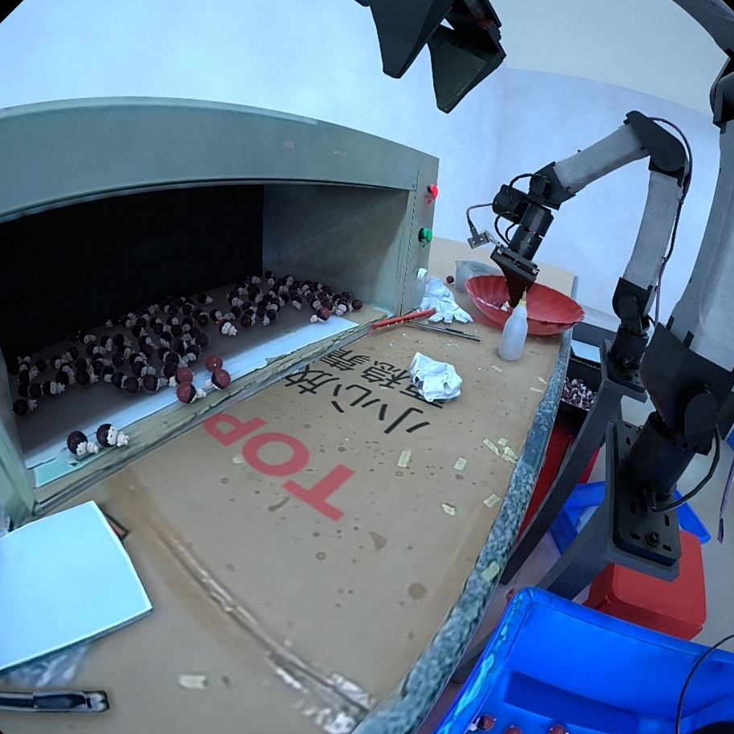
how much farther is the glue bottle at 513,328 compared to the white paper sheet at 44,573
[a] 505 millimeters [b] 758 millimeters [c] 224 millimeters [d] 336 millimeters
d
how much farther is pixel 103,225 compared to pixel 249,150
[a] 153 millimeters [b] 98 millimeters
a
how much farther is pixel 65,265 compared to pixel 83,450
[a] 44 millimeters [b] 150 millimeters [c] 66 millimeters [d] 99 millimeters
b
